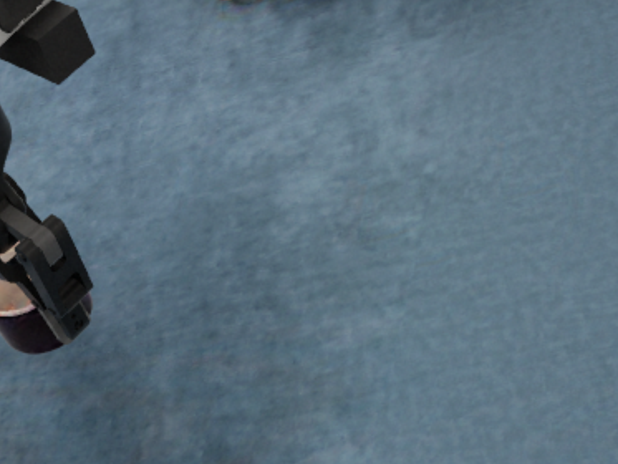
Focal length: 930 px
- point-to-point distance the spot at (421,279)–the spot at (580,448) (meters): 0.140
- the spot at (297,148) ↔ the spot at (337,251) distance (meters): 0.104
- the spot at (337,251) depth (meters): 0.590
